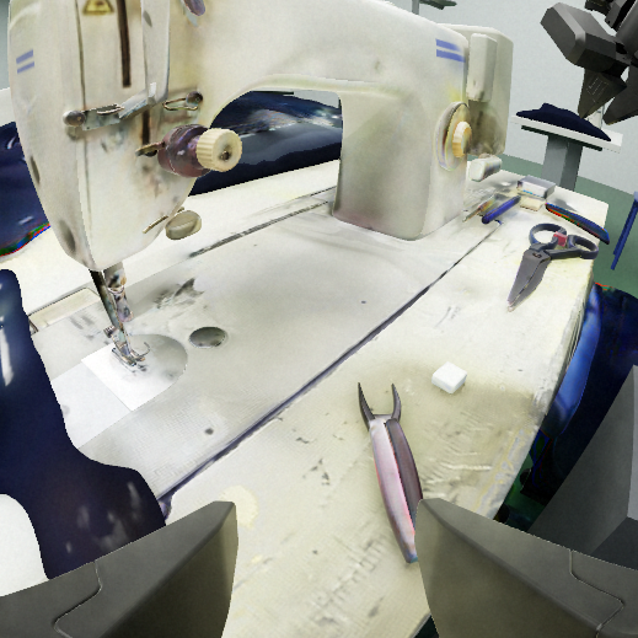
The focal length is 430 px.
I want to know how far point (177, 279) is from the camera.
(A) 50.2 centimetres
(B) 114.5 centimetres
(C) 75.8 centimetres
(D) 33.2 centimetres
(D)
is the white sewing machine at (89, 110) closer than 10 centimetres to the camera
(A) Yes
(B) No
(B)
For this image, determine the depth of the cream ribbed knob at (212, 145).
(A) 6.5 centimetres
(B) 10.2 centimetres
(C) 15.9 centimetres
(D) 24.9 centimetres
(C)
